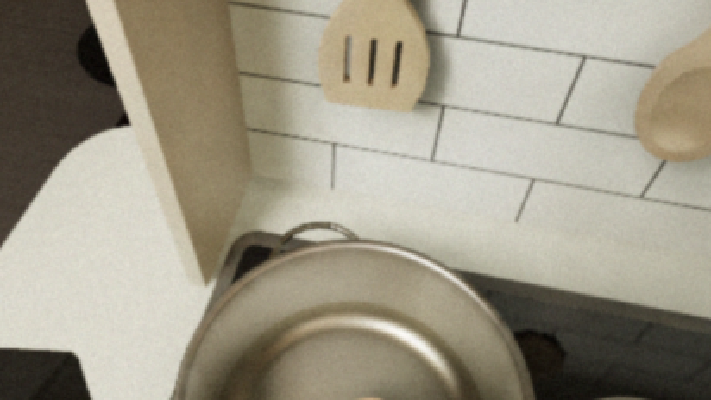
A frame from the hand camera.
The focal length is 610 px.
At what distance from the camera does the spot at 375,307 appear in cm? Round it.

27 centimeters.

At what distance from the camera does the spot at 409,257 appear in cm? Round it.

24 centimeters.

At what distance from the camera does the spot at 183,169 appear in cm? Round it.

23 centimeters.

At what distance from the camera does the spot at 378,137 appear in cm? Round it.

29 centimeters.

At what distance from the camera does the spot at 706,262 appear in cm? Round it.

31 centimeters.

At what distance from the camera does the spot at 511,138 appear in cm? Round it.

27 centimeters.

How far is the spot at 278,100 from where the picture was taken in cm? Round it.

28 centimeters.

